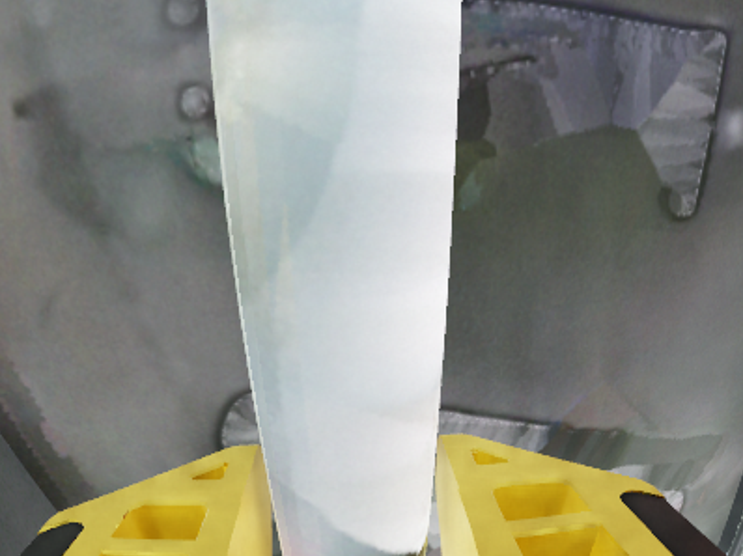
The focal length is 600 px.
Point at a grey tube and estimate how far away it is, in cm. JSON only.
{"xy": [301, 101], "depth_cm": 6.8}
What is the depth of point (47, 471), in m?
0.13
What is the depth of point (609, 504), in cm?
6.6
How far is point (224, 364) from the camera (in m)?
0.13
